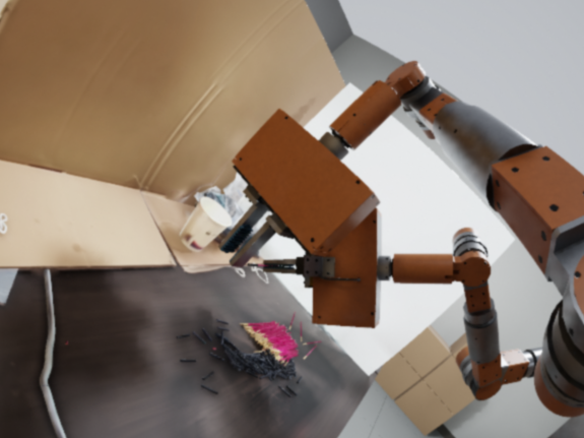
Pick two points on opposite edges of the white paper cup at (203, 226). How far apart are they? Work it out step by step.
Actual size ≈ 6.1 cm
Opposite edges: (191, 214), (215, 237)
Size in pixels = sqrt((215 - 191)^2 + (237 - 214)^2) = 33 px
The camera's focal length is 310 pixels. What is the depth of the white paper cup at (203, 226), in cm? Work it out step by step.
Distance from the camera = focal length * actual size / size in pixels = 310 * 6.1 / 33 = 57.3 cm
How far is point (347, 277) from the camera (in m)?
0.40
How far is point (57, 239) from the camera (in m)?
0.29
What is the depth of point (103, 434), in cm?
19.4
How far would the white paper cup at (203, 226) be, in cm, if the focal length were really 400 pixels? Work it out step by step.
Distance from the camera = focal length * actual size / size in pixels = 400 * 6.1 / 33 = 73.9 cm
